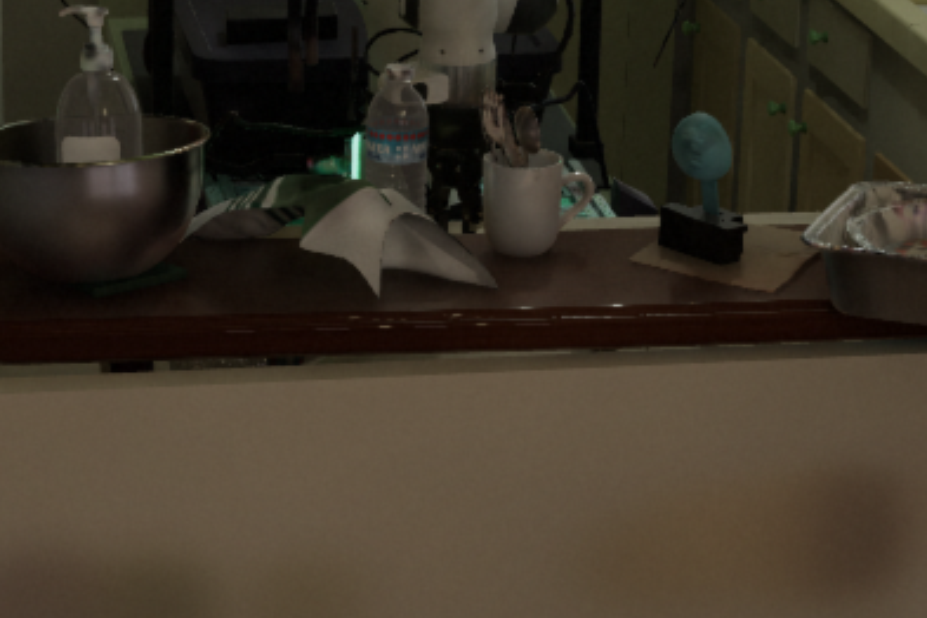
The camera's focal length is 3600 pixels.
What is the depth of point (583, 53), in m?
4.82
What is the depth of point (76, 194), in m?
3.54
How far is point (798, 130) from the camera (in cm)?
601.3
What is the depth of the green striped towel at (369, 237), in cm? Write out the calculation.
Physical size ~ 27.3 cm
Endpoints: (228, 200), (485, 269)
Apparent size = sqrt((485 - 228)**2 + (269 - 200)**2) = 266 px
Distance = focal length * physical size / apparent size = 3600 * 27.3 / 266 = 369.5 cm
